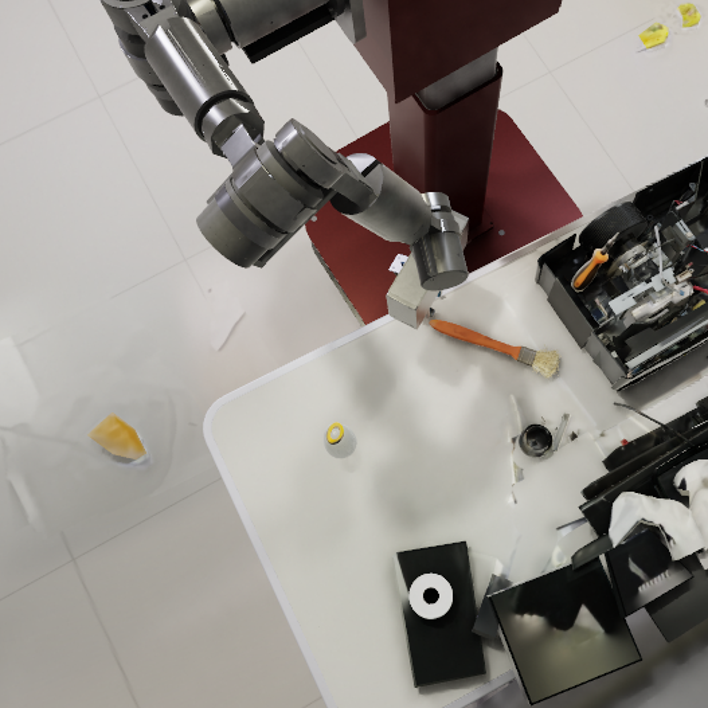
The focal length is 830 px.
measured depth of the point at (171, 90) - 77.4 centimetres.
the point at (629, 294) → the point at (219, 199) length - 65.5 centimetres.
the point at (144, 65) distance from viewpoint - 88.2 centimetres.
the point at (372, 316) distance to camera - 169.7 centimetres.
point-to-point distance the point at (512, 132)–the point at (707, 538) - 105.3 centimetres.
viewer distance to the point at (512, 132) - 178.0 centimetres.
